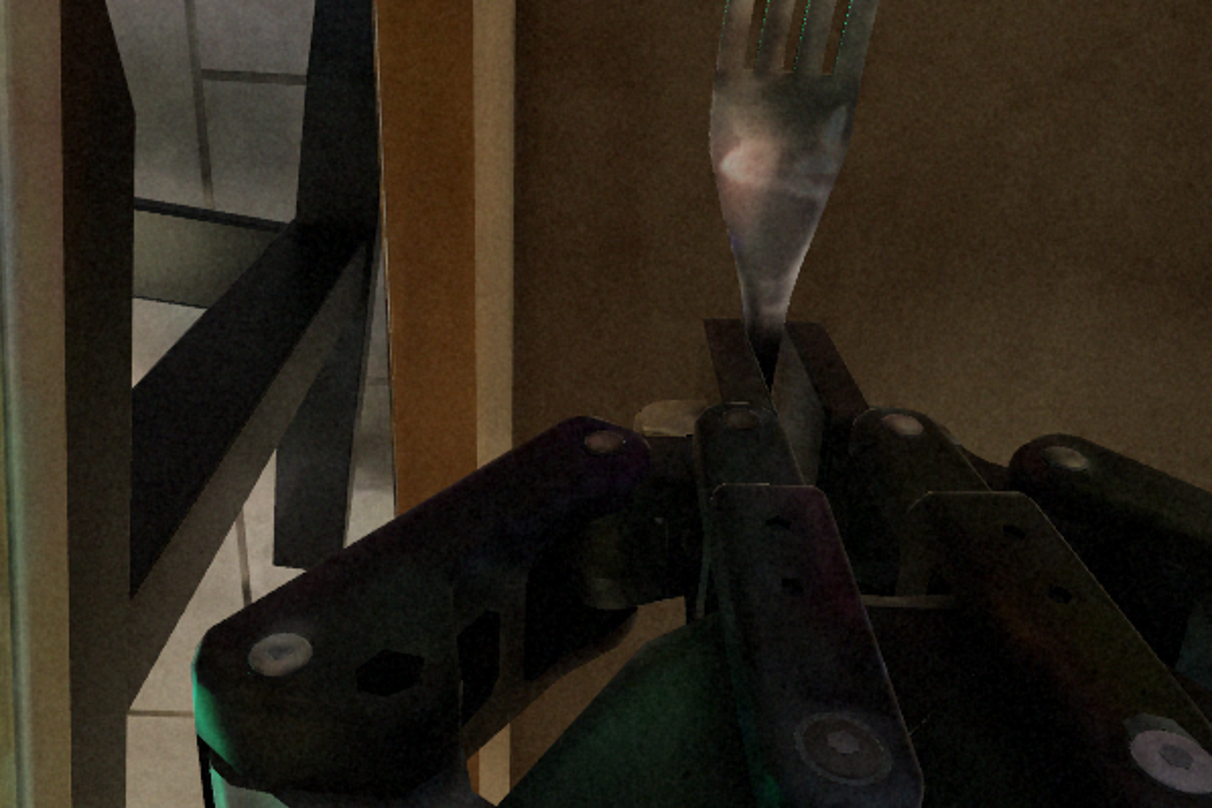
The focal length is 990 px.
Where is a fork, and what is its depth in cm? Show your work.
Location: (774, 161)
Endpoints: (712, 84), (854, 115)
Size in pixels = sqrt((854 - 712)^2 + (115 - 84)^2) = 145 px
Actual size ≈ 2.3 cm
Depth = focal length * actual size / size in pixels = 990 * 2.3 / 145 = 15.7 cm
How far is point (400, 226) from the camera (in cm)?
19.4
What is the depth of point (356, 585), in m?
0.09
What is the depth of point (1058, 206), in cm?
35.8
